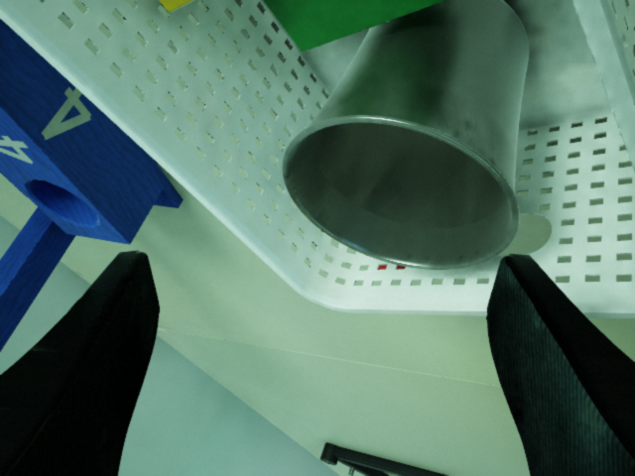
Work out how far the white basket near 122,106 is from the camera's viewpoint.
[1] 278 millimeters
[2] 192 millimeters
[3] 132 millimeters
[2]
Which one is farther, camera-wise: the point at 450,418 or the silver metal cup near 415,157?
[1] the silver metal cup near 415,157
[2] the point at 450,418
[2]
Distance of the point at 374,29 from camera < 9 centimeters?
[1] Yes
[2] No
[2]
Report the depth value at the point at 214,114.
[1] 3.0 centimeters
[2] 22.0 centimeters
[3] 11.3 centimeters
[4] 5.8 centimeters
[2]
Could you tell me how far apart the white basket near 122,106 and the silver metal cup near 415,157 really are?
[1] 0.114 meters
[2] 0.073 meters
[1]
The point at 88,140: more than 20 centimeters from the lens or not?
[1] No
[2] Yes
[2]
